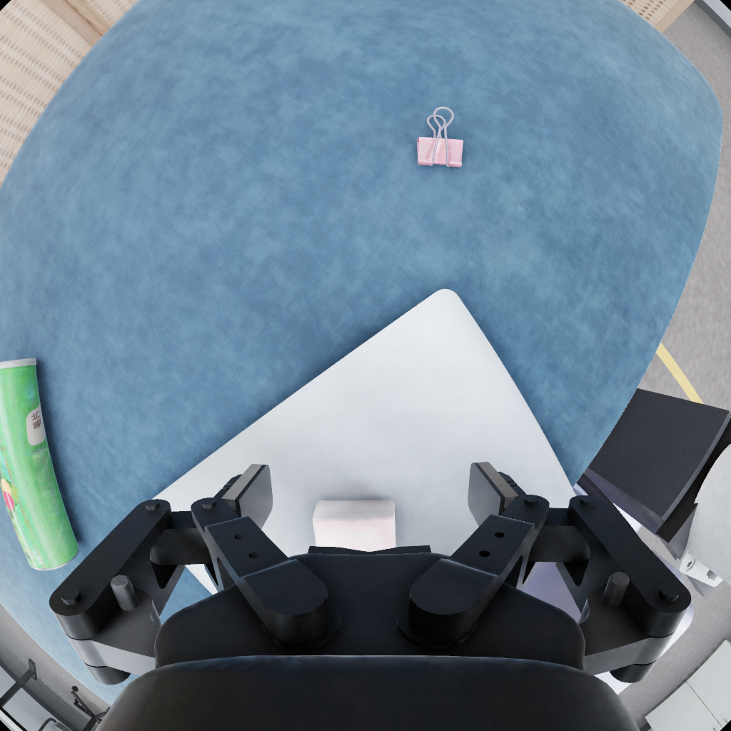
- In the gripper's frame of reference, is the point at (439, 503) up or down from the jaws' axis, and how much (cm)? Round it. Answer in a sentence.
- For the arm to point straight at the point at (439, 503), its up/down shift in the tool frame is 5cm down.
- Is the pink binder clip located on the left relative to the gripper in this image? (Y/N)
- N
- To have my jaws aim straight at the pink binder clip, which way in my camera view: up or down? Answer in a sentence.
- Go up.
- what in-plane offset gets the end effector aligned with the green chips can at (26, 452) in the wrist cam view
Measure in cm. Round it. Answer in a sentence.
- Go 31cm to the left and 3cm down.
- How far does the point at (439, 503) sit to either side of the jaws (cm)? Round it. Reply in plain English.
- 5cm to the right to line up with the point at (439, 503).
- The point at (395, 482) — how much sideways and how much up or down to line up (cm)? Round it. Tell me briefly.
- Just 2cm to the right and 4cm down.
